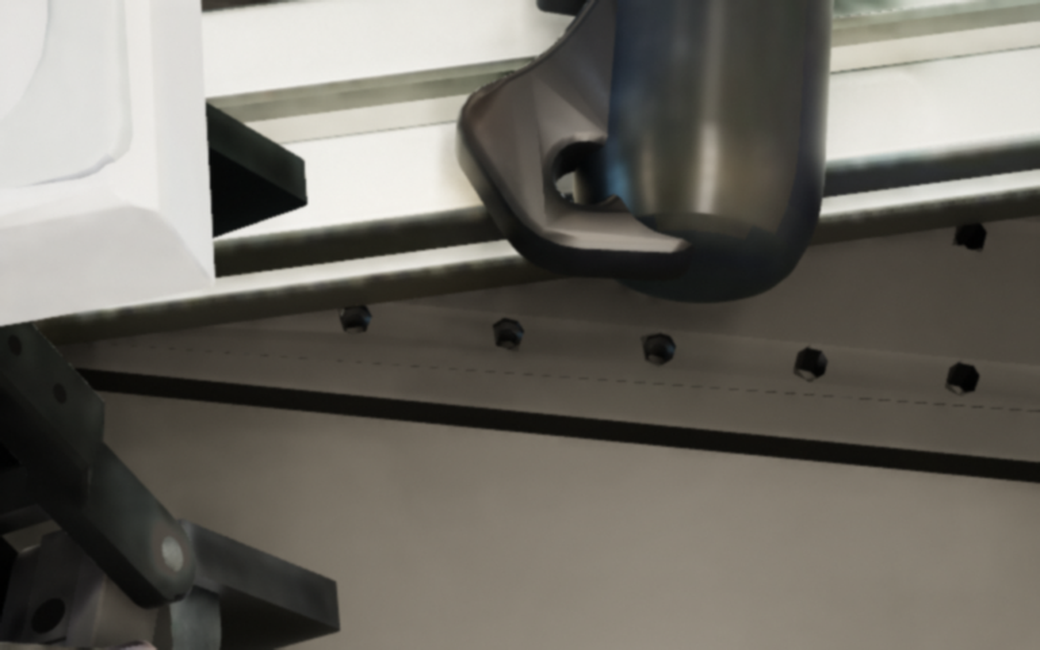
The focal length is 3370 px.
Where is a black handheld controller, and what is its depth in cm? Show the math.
Location: (711, 187)
Edge pixels: (455, 151), (825, 151)
Apparent size = 825 - 455 = 370 px
Actual size ~ 5.4 cm
Distance from the camera = focal length * actual size / apparent size = 3370 * 5.4 / 370 = 49.2 cm
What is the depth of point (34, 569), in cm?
42.2
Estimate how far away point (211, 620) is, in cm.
43.3
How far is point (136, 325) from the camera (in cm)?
55.1
